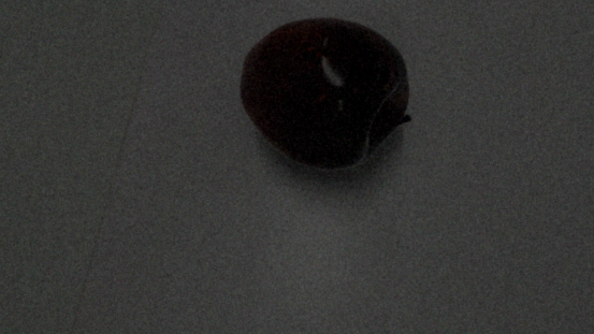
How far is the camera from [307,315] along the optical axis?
184mm

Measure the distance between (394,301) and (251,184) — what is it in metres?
0.108

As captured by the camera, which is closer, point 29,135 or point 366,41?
point 366,41

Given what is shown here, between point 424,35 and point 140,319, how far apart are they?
0.265 metres

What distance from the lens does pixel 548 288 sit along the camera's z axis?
0.174 metres

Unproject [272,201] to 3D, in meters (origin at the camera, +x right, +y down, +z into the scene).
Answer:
(-0.017, 0.022, 0.205)

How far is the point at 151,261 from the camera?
0.205m

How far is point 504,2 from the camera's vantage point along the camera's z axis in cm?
22.1

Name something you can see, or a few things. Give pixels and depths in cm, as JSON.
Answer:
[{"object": "dark red apple", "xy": [307, 78], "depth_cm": 14.0}]

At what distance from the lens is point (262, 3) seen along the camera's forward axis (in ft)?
0.821

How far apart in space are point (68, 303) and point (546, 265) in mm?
288

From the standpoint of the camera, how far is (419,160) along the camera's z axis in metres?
0.200

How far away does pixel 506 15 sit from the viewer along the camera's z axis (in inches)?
8.60

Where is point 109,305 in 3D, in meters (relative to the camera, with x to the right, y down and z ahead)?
(-0.124, 0.091, 0.200)

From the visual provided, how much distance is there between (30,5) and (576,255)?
482mm

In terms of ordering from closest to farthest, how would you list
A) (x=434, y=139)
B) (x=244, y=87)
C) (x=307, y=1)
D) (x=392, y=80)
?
(x=392, y=80)
(x=244, y=87)
(x=434, y=139)
(x=307, y=1)

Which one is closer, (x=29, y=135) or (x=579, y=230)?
(x=579, y=230)

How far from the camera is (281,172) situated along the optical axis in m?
0.209
